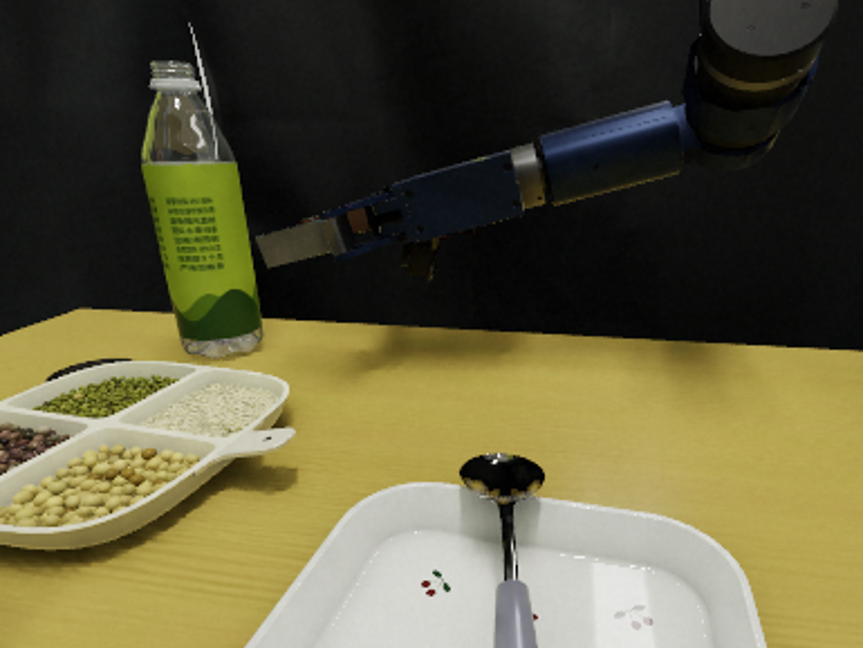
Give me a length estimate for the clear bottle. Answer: 8.1 in
